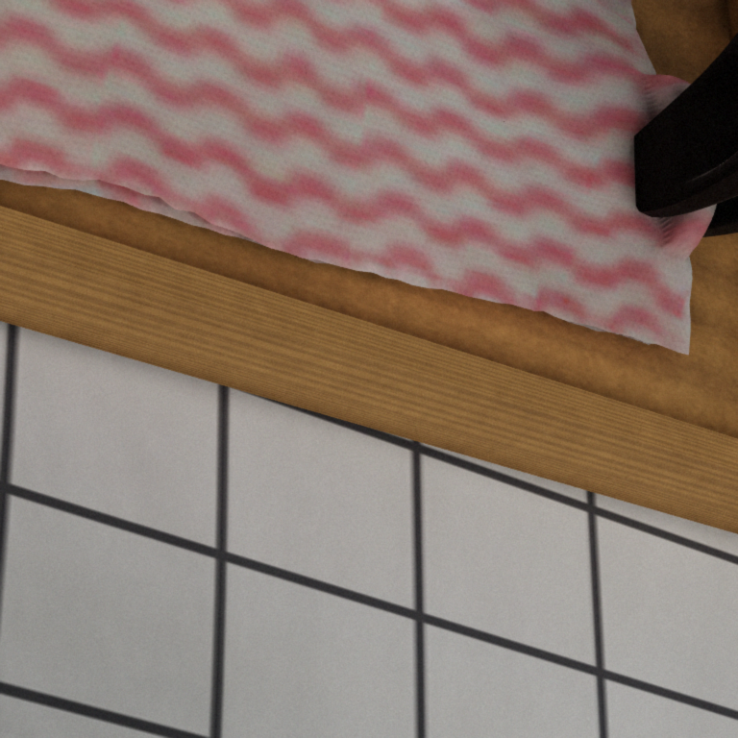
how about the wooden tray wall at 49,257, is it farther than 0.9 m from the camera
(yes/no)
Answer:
No.
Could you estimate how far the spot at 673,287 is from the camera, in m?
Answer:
0.569 m.
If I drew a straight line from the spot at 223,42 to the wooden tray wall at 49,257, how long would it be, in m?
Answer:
0.084 m.
